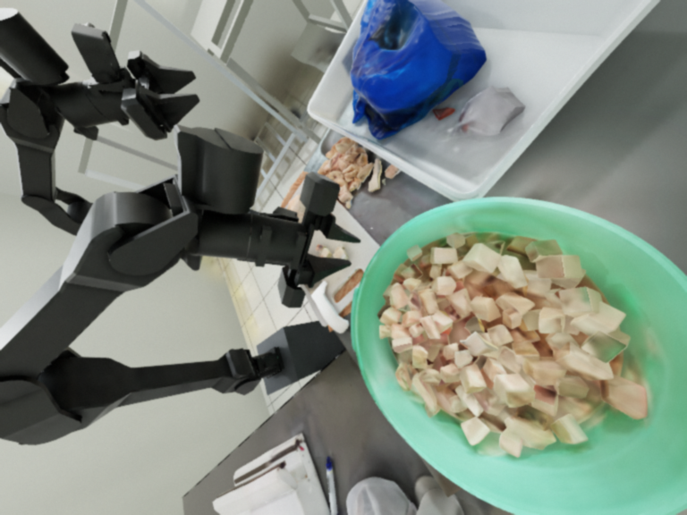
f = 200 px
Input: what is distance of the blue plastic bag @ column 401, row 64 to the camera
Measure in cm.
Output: Approximately 33.8 centimeters.
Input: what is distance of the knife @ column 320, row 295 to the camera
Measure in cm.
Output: Approximately 49.0 centimeters.
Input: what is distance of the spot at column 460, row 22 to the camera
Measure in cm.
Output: Approximately 34.9 centimeters.
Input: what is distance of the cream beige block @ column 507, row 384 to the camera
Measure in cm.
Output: Approximately 20.9 centimeters.
